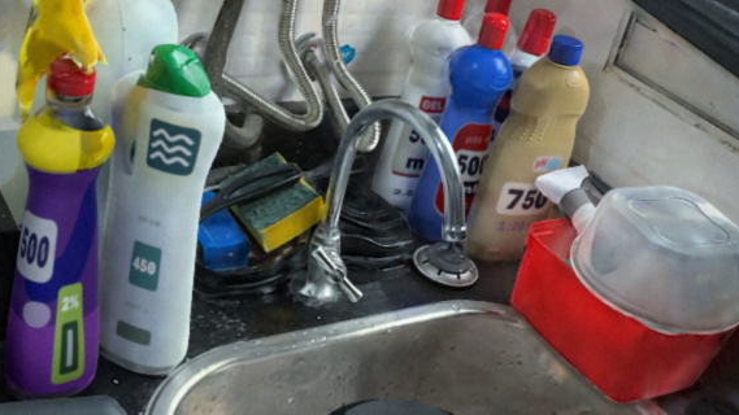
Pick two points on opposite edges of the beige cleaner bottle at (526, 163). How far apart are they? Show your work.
True span ≈ 24.9 cm
Edges: (491, 260), (572, 37)
Span in the image = sqrt((572 - 491)^2 + (260 - 37)^2) = 237 px
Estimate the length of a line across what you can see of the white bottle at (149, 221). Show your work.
True span ≈ 7.1 cm
Edges: (105, 218), (198, 225)
Span in the image = sqrt((198 - 105)^2 + (225 - 218)^2) = 93 px
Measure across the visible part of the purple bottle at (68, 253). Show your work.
True span ≈ 5.4 cm
Edges: (18, 251), (98, 255)
Span in the image = sqrt((98 - 18)^2 + (255 - 251)^2) = 80 px
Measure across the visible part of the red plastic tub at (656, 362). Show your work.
True span ≈ 18.6 cm
Edges: (518, 267), (699, 375)
Span in the image = sqrt((699 - 518)^2 + (375 - 267)^2) = 211 px
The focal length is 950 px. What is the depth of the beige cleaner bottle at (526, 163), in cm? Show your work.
Depth = focal length * true span / span in the image = 950 * 24.9 / 237 = 99.8 cm
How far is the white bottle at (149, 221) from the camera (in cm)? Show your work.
Depth = focal length * true span / span in the image = 950 * 7.1 / 93 = 72.5 cm
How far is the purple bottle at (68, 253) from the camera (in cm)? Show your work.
Depth = focal length * true span / span in the image = 950 * 5.4 / 80 = 64.1 cm
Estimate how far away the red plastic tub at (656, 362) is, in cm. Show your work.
Depth = focal length * true span / span in the image = 950 * 18.6 / 211 = 83.7 cm
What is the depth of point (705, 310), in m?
0.79
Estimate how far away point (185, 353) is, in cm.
75.4
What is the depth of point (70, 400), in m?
0.64
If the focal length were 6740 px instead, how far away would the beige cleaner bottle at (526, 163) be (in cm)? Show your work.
Depth = focal length * true span / span in the image = 6740 * 24.9 / 237 = 708.1 cm
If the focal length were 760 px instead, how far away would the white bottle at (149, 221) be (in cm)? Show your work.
Depth = focal length * true span / span in the image = 760 * 7.1 / 93 = 58.0 cm
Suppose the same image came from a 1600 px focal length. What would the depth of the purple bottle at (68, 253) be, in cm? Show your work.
Depth = focal length * true span / span in the image = 1600 * 5.4 / 80 = 108.0 cm
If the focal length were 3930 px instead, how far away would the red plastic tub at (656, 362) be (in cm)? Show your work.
Depth = focal length * true span / span in the image = 3930 * 18.6 / 211 = 346.4 cm
